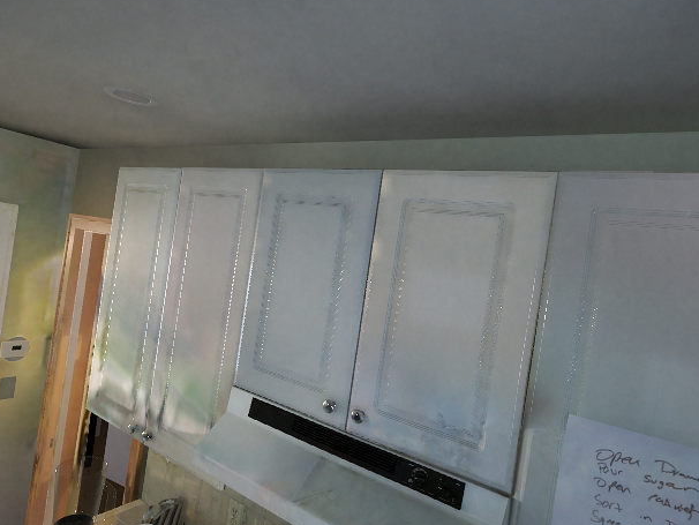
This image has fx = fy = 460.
I need to know: is point (297,427) nearer the camera than the cabinet door located at (143,218) is? Reply YES or NO. YES
Which object has the greater depth, point (396,14) or point (407,211)? Point (407,211)
Q: distance between the cabinet door located at (143,218) and point (297,427) in meters? No need to be exact. 0.9 m
I'm wondering how far point (396,14) is from point (407,211). Answer in meters. No need to be exact. 0.4 m
How far away does point (113,249) sit from the point where this was shot in meters? No need to be exact. 1.7 m
Which is the more distant of point (136,125) and point (196,325)? Point (136,125)
How much distance lies between point (136,125) and point (113,249), point to point in meters? No need to be exact. 0.5 m
Camera distance of point (318,295) in meters? No need to be exact. 1.1 m
